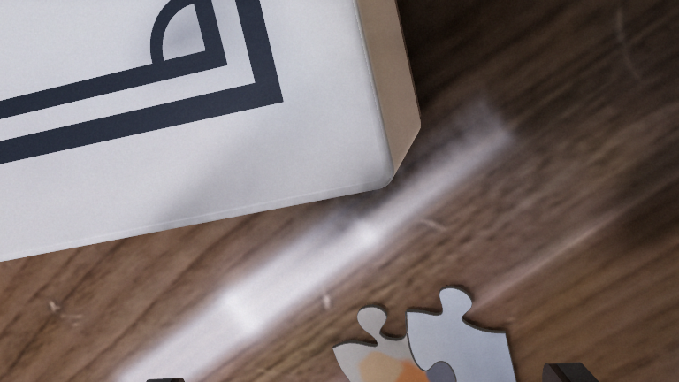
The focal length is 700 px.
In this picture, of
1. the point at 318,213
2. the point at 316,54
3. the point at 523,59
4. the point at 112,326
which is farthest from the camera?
the point at 112,326

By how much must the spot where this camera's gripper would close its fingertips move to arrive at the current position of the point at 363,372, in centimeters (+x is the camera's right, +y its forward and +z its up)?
(0.2, 6.7, -0.9)

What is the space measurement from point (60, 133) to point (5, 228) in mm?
23

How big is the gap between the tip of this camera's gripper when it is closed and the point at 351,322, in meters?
0.067

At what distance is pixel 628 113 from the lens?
186 millimetres

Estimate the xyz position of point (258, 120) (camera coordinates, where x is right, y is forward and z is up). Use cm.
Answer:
(-1.4, 12.0, 1.2)

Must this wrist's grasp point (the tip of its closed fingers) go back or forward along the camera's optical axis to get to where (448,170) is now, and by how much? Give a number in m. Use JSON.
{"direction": "forward", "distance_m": 0.051}

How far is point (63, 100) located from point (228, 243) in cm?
9.7

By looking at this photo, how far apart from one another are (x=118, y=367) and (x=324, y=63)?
0.522 ft

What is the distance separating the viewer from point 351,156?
0.387ft

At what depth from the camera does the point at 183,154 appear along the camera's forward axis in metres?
0.124

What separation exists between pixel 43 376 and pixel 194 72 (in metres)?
0.165

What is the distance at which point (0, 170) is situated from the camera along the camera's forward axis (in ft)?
0.431

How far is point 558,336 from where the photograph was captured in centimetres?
20.3

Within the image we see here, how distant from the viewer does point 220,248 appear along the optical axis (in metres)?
0.217

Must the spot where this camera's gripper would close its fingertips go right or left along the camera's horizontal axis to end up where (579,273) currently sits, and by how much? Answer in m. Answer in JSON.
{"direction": "right", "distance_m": 0.062}

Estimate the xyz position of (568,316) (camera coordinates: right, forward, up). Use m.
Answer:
(0.065, 0.201, -0.036)

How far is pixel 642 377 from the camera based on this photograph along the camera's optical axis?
201 millimetres

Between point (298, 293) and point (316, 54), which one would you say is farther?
point (298, 293)

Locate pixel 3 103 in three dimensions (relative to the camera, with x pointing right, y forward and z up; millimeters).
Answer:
(-61, 128, 16)

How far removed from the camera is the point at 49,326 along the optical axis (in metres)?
0.235

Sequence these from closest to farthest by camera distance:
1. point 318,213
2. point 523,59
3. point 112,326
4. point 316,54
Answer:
point 316,54, point 523,59, point 318,213, point 112,326

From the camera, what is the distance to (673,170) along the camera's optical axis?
187 mm

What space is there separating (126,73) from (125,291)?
0.397 feet

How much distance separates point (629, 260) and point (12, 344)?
0.656 feet

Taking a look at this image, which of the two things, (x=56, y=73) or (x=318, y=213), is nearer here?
(x=56, y=73)

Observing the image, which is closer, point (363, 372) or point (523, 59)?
point (523, 59)
